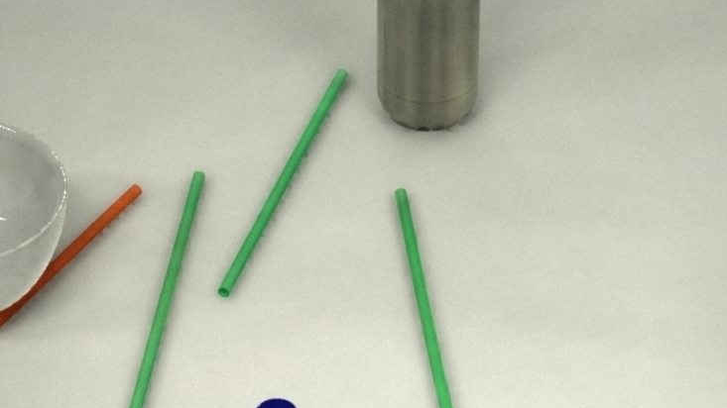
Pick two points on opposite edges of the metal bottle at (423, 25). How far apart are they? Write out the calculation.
Physical span ≈ 6.9 cm
Edges: (376, 25), (479, 25)
Apparent span = 479 - 376 = 103 px
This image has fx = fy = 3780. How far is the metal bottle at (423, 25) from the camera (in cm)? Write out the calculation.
Distance from the camera = focal length × physical span / apparent span = 3780 × 6.9 / 103 = 253.2 cm
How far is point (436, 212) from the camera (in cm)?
250.0
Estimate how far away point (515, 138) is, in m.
2.565
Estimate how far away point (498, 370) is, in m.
2.376
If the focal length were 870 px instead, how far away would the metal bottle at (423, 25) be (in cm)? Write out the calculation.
Distance from the camera = focal length × physical span / apparent span = 870 × 6.9 / 103 = 58.3 cm
